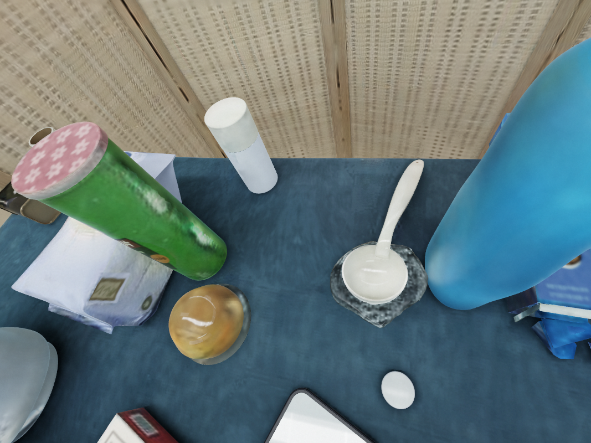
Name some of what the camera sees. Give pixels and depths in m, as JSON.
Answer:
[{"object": "white disc", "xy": [403, 396], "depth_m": 0.230}, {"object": "green chips can", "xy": [143, 222], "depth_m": 0.237}, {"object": "white ladle", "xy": [400, 279], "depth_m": 0.271}]

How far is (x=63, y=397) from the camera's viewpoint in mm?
319

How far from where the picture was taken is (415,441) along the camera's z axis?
0.222 m

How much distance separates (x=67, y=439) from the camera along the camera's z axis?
294 millimetres

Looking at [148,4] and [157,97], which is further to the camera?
[157,97]

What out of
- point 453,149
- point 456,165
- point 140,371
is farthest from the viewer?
point 453,149

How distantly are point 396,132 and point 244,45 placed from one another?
1.822 feet

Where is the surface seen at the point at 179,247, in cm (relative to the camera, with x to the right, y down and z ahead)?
(-12.4, 2.8, 28.2)

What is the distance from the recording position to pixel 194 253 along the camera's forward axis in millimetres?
302

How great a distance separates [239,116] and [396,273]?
0.249 metres

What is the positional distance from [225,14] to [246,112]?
1.827ft

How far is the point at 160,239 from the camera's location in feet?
0.851

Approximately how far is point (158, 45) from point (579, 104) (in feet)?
3.043

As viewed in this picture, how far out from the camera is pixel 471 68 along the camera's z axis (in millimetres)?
626

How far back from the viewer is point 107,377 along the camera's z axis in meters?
0.318

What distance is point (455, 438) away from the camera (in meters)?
0.216

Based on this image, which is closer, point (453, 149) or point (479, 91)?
point (479, 91)

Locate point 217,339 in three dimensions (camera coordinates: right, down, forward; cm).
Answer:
(-8.3, 12.7, 27.8)
